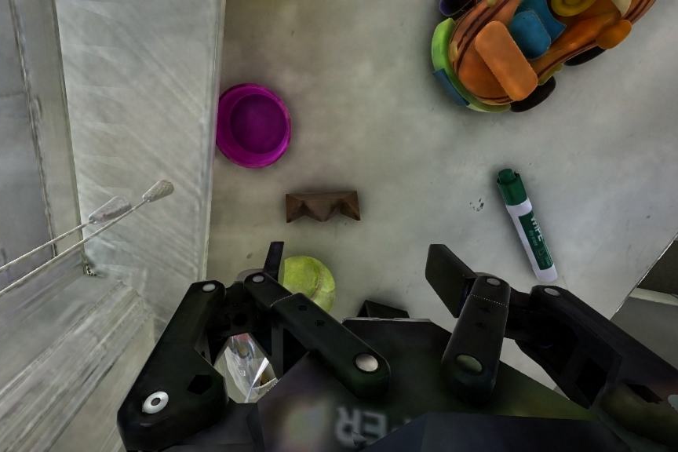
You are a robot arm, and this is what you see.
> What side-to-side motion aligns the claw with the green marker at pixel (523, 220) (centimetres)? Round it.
16 cm right
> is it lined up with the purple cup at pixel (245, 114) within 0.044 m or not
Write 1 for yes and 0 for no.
0
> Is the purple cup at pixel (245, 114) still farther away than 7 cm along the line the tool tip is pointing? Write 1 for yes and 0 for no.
1
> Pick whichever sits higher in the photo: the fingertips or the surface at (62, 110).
the surface at (62, 110)
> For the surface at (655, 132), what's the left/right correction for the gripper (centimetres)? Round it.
25 cm right
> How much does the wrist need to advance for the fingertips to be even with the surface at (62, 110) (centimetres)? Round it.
3 cm
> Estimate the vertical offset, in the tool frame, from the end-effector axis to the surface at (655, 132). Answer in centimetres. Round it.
6 cm up
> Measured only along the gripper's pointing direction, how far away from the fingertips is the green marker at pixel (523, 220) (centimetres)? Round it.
8 cm
